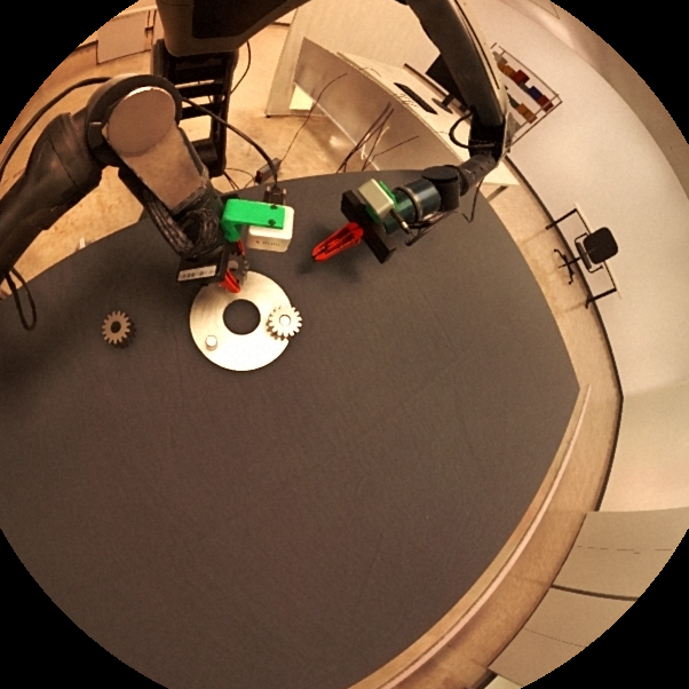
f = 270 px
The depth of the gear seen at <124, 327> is 9.8 inches.
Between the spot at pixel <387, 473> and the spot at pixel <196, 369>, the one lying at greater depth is the spot at pixel <387, 473>.
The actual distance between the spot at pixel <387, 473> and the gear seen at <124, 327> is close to 15.8 inches.
